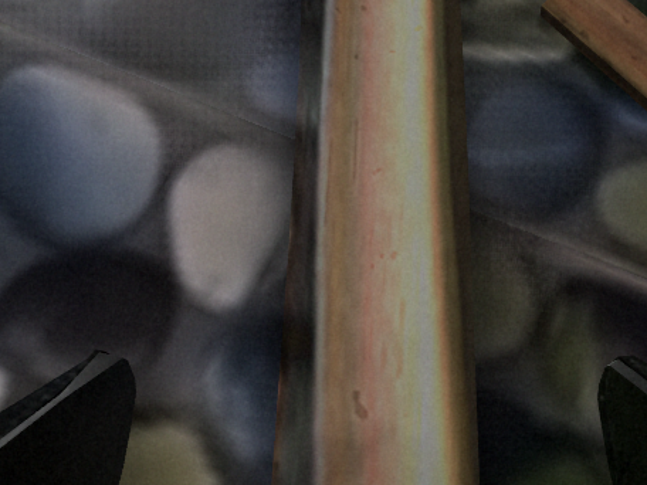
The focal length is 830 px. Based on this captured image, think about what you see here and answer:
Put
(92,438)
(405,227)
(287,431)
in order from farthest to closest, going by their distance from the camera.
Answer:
(405,227)
(287,431)
(92,438)

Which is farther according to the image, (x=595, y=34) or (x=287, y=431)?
(x=595, y=34)

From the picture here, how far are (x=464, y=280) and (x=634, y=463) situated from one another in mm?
60

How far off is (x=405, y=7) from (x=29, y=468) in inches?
5.75

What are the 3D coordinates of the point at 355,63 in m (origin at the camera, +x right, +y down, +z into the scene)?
(0.008, -0.044, 0.202)

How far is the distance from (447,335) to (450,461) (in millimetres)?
26

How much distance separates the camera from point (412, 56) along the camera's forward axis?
0.204 m

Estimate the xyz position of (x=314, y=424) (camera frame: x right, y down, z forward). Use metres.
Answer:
(-0.002, 0.036, 0.166)

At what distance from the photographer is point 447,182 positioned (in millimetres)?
189

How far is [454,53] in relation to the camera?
0.202 m

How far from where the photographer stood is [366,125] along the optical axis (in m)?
0.196

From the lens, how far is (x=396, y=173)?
19.2 cm

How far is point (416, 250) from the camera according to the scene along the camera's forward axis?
0.184 m

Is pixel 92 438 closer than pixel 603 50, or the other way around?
pixel 92 438

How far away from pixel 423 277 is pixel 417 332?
1.3 centimetres

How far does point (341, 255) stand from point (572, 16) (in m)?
0.086

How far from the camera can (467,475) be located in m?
0.162

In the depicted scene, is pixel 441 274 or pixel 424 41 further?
pixel 424 41

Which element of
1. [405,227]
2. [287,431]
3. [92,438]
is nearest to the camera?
[92,438]

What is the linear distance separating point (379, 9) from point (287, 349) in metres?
0.092

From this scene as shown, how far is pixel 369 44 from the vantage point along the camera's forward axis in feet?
0.672

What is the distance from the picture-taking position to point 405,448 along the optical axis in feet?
0.546

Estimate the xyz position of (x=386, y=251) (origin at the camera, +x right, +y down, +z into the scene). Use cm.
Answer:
(1.4, 0.2, 18.4)
